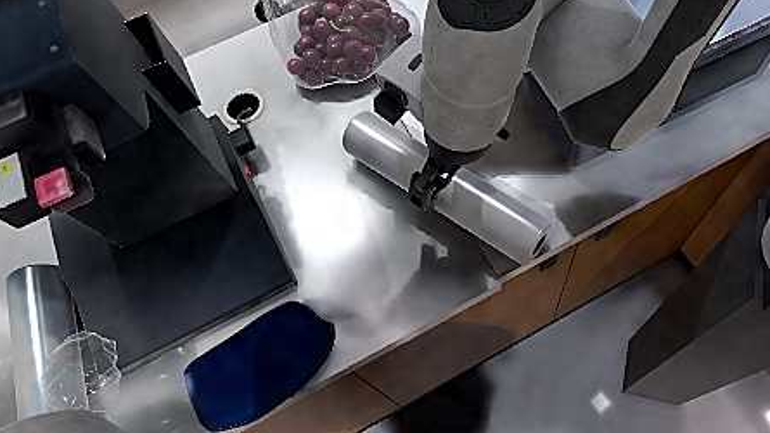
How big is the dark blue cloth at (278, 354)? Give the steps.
Actual size ≈ 18.0 cm
Opposite edges: (194, 410), (328, 322)
Apparent size = √((328 - 194)² + (410 - 322)²) = 160 px
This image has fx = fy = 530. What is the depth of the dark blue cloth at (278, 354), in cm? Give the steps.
Depth = focal length · actual size / apparent size = 530 · 18.0 / 160 = 59.6 cm
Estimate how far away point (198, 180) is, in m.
0.643
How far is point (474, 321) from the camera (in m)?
1.029
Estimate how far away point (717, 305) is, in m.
0.785
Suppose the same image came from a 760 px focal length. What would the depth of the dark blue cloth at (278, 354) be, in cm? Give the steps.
Depth = focal length · actual size / apparent size = 760 · 18.0 / 160 = 85.5 cm
